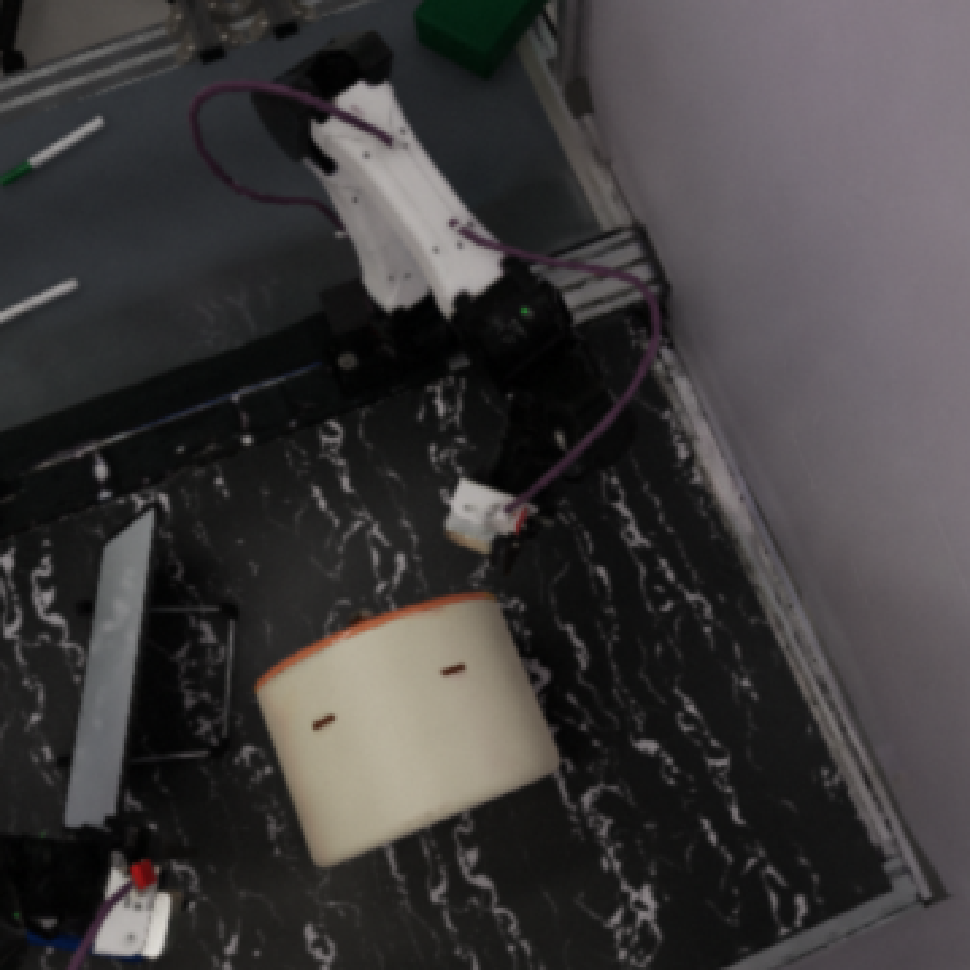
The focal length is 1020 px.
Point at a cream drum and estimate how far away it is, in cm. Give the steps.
Location: (387, 766)
Edge pixels: (281, 764), (523, 665)
Size in the image = sqrt((523 - 281)^2 + (764 - 665)^2) = 261 px
True size: about 22.6 cm
Distance = focal length * true size / size in the image = 1020 * 22.6 / 261 = 88.3 cm
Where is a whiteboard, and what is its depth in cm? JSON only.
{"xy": [131, 582], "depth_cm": 97.1}
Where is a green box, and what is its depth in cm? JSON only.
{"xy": [476, 28], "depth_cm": 122.9}
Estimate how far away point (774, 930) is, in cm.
103.4
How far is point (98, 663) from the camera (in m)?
1.02
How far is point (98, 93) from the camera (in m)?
1.27
